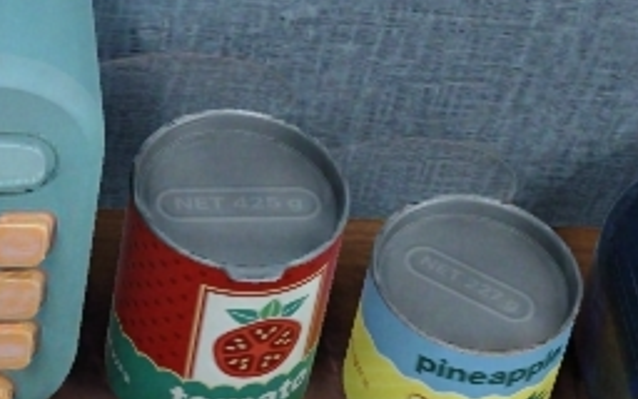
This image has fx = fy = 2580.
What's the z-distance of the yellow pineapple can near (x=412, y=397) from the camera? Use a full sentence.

The distance between the camera and the yellow pineapple can near (x=412, y=397) comes out to 796 mm.

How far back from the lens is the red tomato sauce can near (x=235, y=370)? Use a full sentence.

Measured from the camera, the red tomato sauce can near (x=235, y=370) is 780 mm away.

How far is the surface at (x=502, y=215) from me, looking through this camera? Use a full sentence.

The depth of the surface at (x=502, y=215) is 822 mm.

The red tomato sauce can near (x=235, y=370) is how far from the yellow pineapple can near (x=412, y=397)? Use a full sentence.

The distance of the yellow pineapple can near (x=412, y=397) from the red tomato sauce can near (x=235, y=370) is about 57 mm.

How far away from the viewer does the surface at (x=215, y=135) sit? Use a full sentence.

Relative to the camera, the surface at (x=215, y=135) sits at a depth of 793 mm.

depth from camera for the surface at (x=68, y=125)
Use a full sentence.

The surface at (x=68, y=125) lies at roughly 702 mm from the camera.

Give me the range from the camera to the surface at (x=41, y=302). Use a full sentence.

The camera sees the surface at (x=41, y=302) at a depth of 752 mm.

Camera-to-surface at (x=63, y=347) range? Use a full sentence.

The surface at (x=63, y=347) has a depth from the camera of 768 mm.

